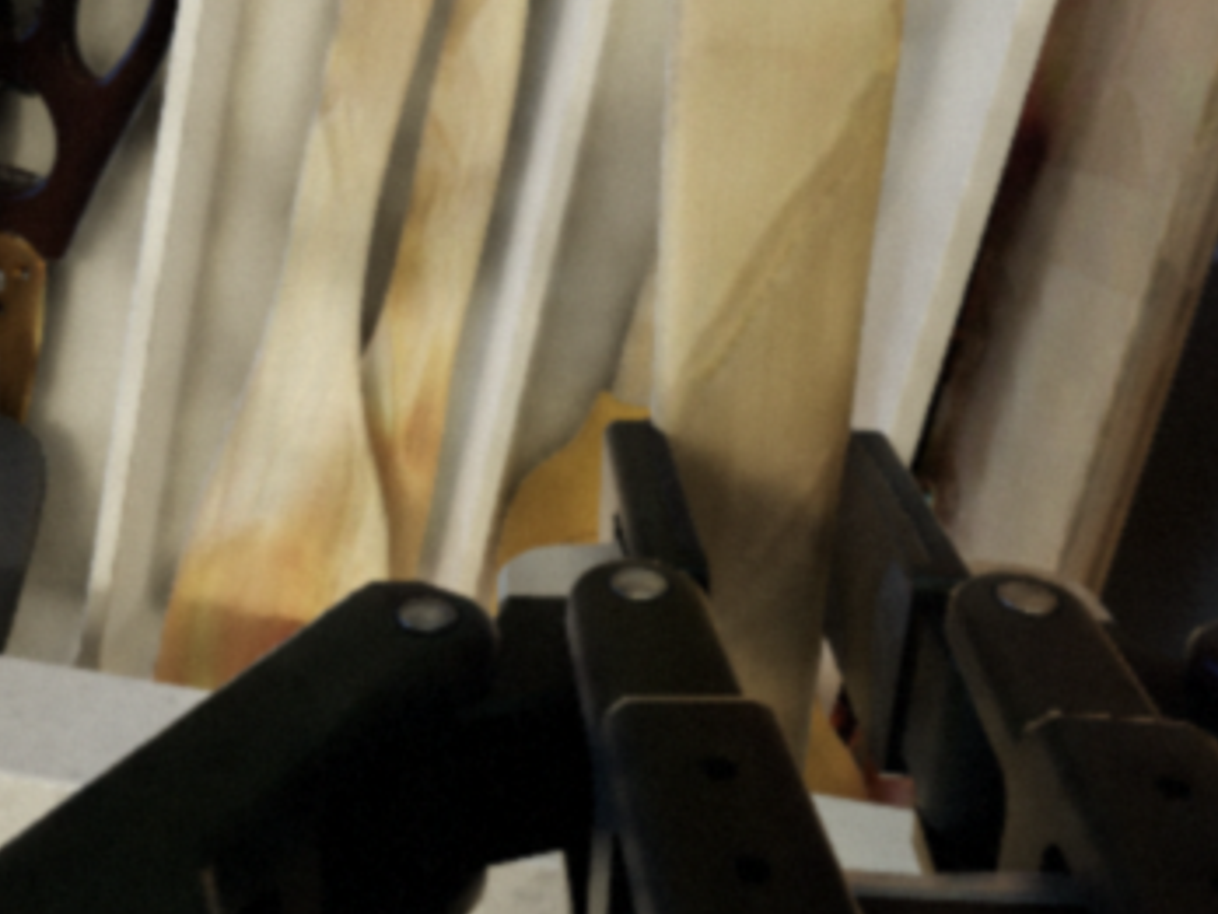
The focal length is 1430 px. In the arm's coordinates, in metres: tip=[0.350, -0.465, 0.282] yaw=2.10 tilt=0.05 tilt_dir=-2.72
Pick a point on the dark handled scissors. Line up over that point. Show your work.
Dark handled scissors: at (82, 124)
Spot straight below the gripper: (596, 166)
Error right in the picture ≈ -0.130 m
Error up in the picture ≈ 0.012 m
Picture right, in the arm's axes = (cos(yaw), sin(yaw)) = (cos(2.10), sin(2.10)) = (-0.505, 0.863)
Picture up, in the arm's axes = (-sin(yaw), cos(yaw)) = (-0.863, -0.505)
Move = error right · picture right + error up · picture up = -0.130 · (-0.505, 0.863) + 0.012 · (-0.863, -0.505) = (0.055, -0.118) m
Goal = tip + move = (0.350, -0.465) + (0.055, -0.118) = (0.405, -0.583) m
Length of the move = √(0.055² + (-0.118)²) = 0.130 m
Lined up before the move (within 0.02 m)? 0.130 ≥ 0.02, so no
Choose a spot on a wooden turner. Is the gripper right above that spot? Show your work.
Wooden turner: at (453, 236)
Spot straight below the gripper: (596, 166)
Error right in the picture ≈ -0.037 m
Error up in the picture ≈ -0.018 m
Picture right, in the arm's axes = (cos(yaw), sin(yaw)) = (cos(2.10), sin(2.10)) = (-0.505, 0.863)
Picture up, in the arm's axes = (-sin(yaw), cos(yaw)) = (-0.863, -0.505)
Move = error right · picture right + error up · picture up = -0.037 · (-0.505, 0.863) + (-0.018) · (-0.863, -0.505) = (0.034, -0.023) m
Goal = tip + move = (0.350, -0.465) + (0.034, -0.023) = (0.384, -0.488) m
Length of the move = √(0.034² + (-0.023)²) = 0.041 m
Lined up (within 0.02 m)? 0.041 ≥ 0.02, so no
